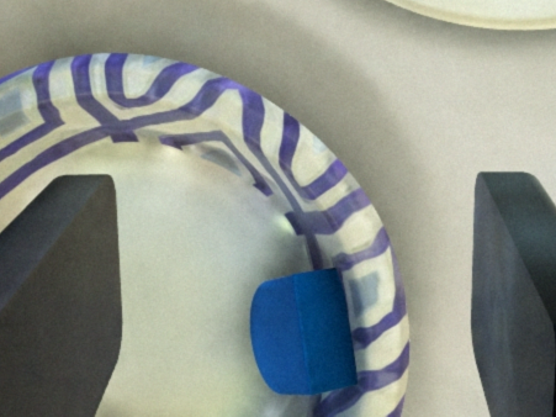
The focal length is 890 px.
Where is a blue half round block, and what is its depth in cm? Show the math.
Location: (294, 347)
Opposite edges: (291, 275), (310, 395)
Size in pixels = sqrt((310 - 291)^2 + (395 - 275)^2) = 121 px
Physical size ≈ 3.0 cm
Distance from the camera = focal length * physical size / size in pixels = 890 * 3.0 / 121 = 22.1 cm
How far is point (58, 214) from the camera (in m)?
0.082
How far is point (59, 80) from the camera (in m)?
0.223
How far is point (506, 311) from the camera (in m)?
0.079
